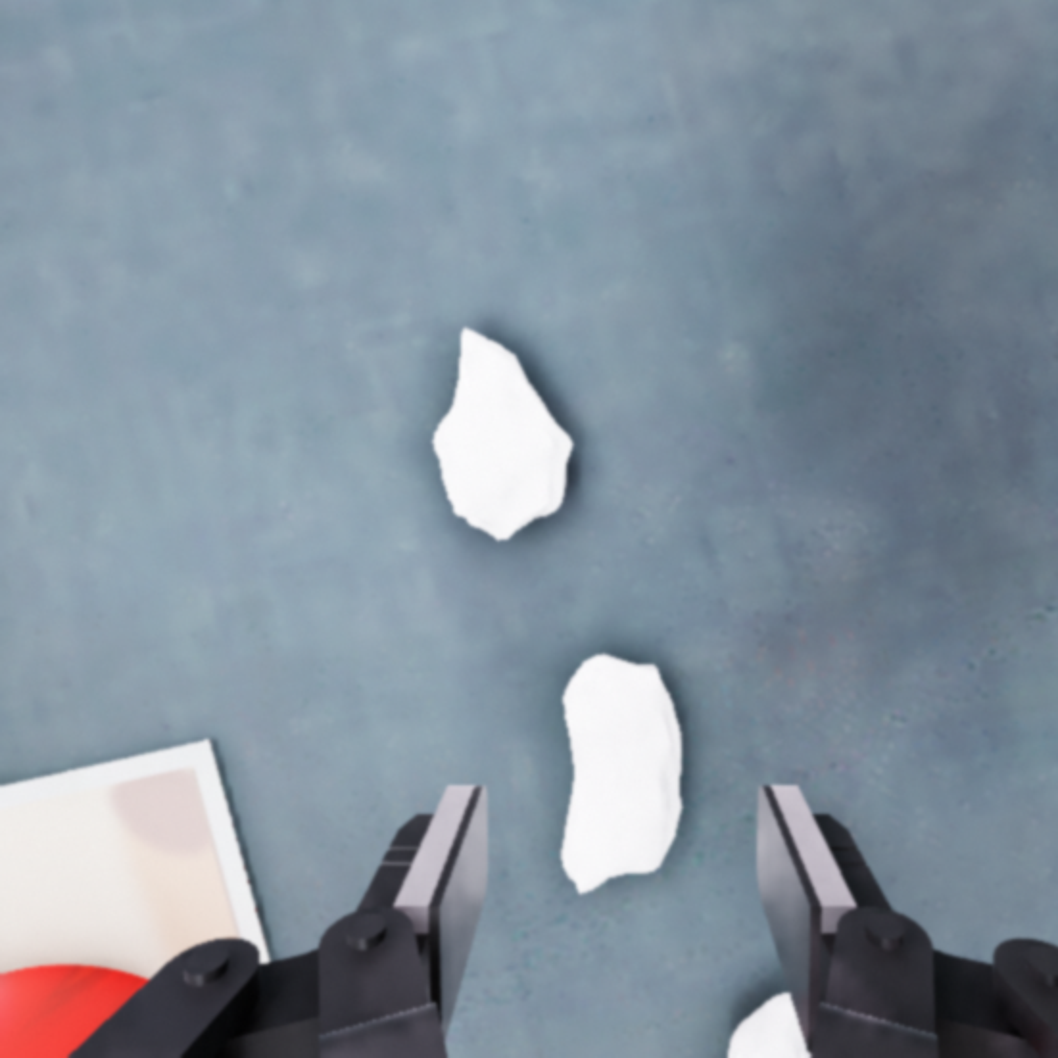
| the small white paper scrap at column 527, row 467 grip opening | 3 cm. |
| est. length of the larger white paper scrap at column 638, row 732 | 5 cm. |
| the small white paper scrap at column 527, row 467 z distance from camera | 17 cm. |
